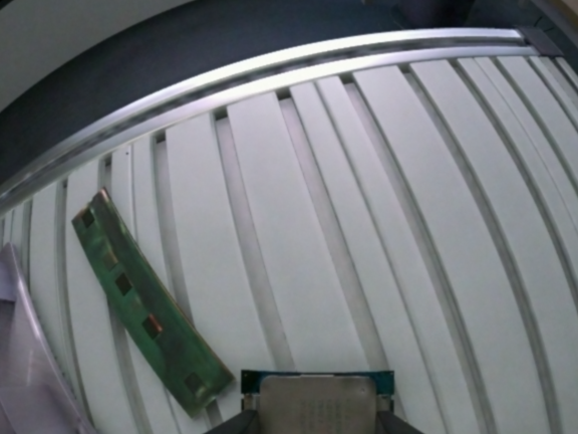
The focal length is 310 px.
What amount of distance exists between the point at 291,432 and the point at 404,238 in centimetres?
9.6

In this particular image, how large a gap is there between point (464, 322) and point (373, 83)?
0.466 ft

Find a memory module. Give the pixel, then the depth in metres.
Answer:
(125, 291), 0.140 metres

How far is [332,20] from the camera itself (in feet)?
4.421

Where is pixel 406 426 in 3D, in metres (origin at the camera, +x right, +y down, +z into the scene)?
(0.031, 0.057, 0.067)

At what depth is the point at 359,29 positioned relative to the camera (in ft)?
4.287

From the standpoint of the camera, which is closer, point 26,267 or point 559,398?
point 559,398

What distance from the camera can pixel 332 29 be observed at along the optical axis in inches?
51.96

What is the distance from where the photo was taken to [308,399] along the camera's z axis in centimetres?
8.8

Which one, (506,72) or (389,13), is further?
(389,13)

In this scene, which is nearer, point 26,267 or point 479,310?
point 479,310

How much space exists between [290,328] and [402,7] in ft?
5.637

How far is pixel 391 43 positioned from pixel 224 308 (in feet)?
0.649

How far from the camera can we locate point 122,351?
141 mm

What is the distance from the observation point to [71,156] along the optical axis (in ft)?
0.641

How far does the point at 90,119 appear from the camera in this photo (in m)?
1.317

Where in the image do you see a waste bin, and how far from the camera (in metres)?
[441, 5], 1.051 metres

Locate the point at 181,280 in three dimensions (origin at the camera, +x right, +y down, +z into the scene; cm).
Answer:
(-5.6, 3.1, 15.1)

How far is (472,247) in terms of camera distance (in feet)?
0.427
